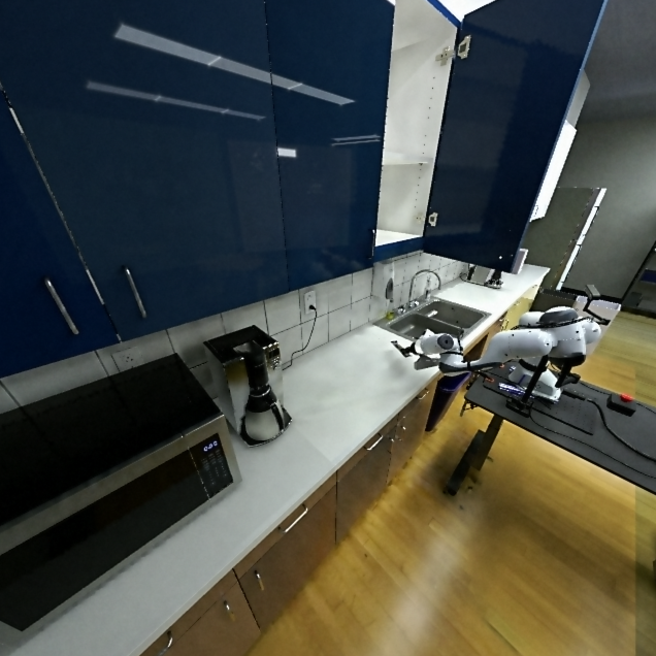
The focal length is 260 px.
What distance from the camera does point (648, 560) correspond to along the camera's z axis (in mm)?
1293

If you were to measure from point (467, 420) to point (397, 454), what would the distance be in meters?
1.01

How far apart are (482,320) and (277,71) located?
188.7 cm

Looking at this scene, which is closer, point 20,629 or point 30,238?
point 30,238

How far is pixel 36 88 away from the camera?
398mm

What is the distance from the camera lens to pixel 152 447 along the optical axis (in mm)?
621

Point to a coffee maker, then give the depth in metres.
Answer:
(261, 362), 0.897 metres

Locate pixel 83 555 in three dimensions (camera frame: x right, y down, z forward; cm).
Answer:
(-53.3, 49.9, 58.2)

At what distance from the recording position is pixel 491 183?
99.3 centimetres

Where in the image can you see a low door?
(269, 593)

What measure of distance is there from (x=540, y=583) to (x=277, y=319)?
187.5 centimetres

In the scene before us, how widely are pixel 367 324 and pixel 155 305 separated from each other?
4.696 feet

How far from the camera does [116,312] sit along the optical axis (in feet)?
1.80

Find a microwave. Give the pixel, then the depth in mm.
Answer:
(10,538), 486 mm

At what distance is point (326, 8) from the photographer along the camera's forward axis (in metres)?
0.62

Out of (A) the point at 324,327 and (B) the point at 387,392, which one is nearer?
(B) the point at 387,392

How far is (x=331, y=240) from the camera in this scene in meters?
0.88

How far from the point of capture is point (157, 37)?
0.46 meters

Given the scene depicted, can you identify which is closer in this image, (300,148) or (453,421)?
(300,148)

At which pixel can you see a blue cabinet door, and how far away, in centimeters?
[501, 107], 90.9 centimeters

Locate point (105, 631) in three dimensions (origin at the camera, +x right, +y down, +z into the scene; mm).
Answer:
(-489, 675, 584)
